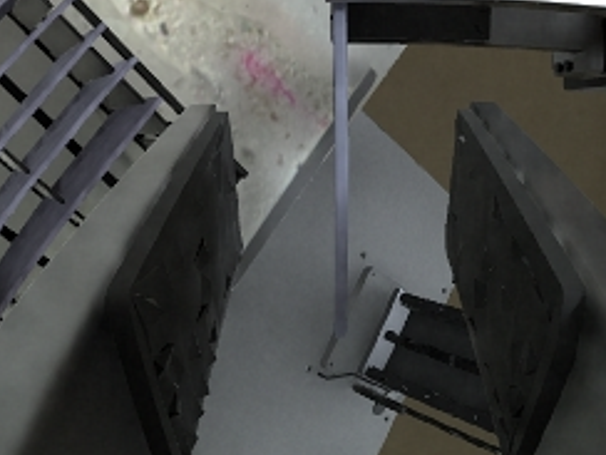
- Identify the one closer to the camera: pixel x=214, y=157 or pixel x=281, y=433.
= pixel x=214, y=157
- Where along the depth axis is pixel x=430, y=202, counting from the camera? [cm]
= 90.2
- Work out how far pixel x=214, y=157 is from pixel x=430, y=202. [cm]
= 86.3
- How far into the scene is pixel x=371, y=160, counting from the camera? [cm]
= 80.5
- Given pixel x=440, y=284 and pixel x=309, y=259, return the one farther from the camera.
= pixel x=440, y=284
